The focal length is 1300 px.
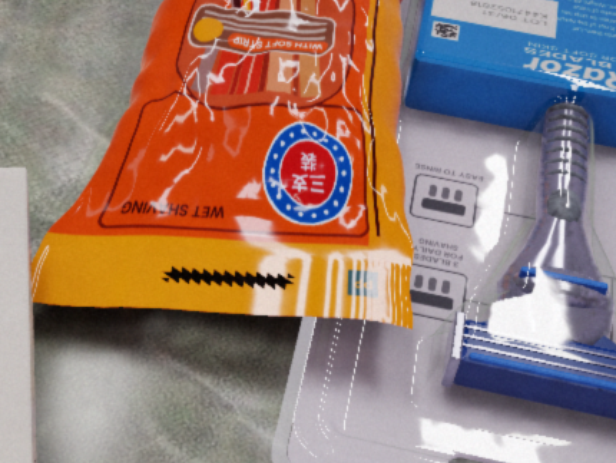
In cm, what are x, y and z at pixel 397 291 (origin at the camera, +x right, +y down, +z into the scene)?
(1.8, 1.2, 26.2)

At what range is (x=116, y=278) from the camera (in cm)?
26.6

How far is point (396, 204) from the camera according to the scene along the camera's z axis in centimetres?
27.7

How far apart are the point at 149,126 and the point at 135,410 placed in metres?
0.065

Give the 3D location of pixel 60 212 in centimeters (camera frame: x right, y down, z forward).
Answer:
(-5.6, -0.4, 29.4)

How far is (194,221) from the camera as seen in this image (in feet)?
0.902

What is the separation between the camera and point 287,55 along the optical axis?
0.297 meters

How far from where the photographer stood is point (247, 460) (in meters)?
0.253

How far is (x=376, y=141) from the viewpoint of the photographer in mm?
283

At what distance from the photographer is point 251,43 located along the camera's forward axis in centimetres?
30.2

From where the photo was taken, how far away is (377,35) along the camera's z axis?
30.6 cm

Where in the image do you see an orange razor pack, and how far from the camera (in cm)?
(288, 70), 29.4 cm

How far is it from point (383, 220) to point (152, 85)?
6.3 cm
